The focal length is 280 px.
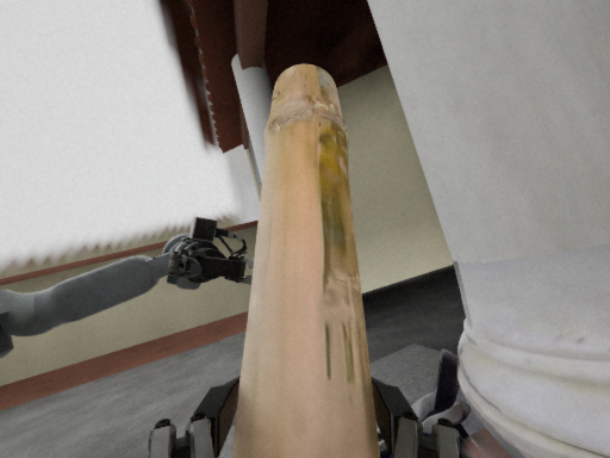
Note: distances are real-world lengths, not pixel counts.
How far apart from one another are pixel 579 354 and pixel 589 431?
0.08 meters

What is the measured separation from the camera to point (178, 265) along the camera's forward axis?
1.149ft

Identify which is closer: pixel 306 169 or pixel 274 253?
pixel 274 253

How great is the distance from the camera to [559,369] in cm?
35.7

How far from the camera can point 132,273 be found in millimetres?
501

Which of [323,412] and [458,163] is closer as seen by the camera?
[323,412]

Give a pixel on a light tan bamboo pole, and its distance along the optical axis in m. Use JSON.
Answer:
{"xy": [288, 404], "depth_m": 0.129}

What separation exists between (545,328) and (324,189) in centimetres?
38.7

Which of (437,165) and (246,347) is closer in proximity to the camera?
(246,347)

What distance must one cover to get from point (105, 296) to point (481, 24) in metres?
0.73

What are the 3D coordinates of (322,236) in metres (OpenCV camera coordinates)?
(0.011, 0.005, 0.181)

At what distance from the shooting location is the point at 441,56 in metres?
0.43

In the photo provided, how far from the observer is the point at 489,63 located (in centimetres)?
38.6

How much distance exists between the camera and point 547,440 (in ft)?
1.16

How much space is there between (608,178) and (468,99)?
194mm

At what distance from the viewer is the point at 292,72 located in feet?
0.97

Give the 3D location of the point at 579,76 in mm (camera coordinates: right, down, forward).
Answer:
(333, -184, 337)

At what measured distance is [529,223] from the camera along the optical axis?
375mm
